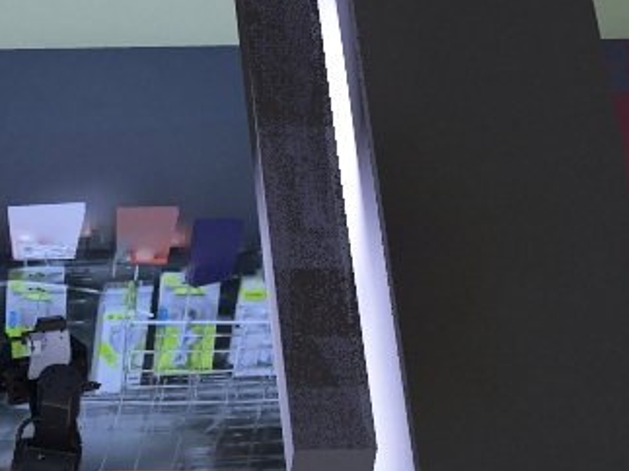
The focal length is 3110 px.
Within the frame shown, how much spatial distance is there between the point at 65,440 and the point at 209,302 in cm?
29.2

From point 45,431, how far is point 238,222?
36.9 centimetres

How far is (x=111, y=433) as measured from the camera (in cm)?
436.7

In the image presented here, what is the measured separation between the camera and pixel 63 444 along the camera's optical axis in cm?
403.7

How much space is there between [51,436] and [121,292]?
0.22 meters

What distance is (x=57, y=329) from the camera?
4087 millimetres

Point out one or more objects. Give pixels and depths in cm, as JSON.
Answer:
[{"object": "pale red pack", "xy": [141, 236], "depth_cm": 402.1}]

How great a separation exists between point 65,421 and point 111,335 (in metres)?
0.19

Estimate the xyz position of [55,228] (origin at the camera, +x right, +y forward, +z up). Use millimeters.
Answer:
(-332, 3975, 9)

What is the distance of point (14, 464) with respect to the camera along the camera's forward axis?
401.5 cm

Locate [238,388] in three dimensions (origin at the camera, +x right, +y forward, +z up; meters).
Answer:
(-0.107, 4.362, -0.215)

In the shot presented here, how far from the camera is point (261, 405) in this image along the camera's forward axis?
4.37 m

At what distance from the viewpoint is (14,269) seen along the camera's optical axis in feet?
13.47

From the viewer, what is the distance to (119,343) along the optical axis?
4.17 metres

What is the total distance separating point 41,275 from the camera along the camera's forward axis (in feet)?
13.54
